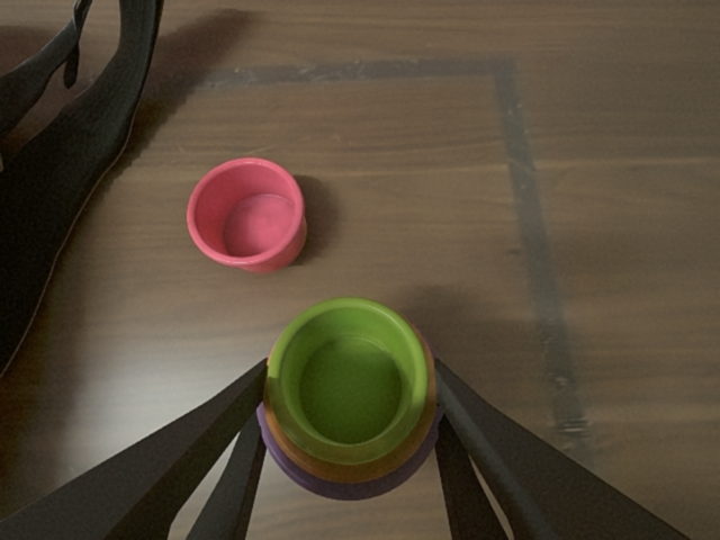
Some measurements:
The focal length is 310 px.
Please identify which of the green round container seen at x=340, y=402 and the pink round container seen at x=237, y=196 is nearest the camera. Tell me briefly. Answer: The green round container is the nearer one.
Of the spot at x=698, y=176 and the spot at x=12, y=479, which is a longer way from the camera? Tell me briefly. Answer: The spot at x=698, y=176, I'd say.
whats closer to the camera the spot at x=339, y=302 or the spot at x=404, y=71
Tell me briefly. Answer: I'd say the spot at x=339, y=302.
Camera-to-spot at x=415, y=197 range, in m? No need to be exact. Tell me briefly. Answer: Roughly 0.22 metres from the viewpoint.
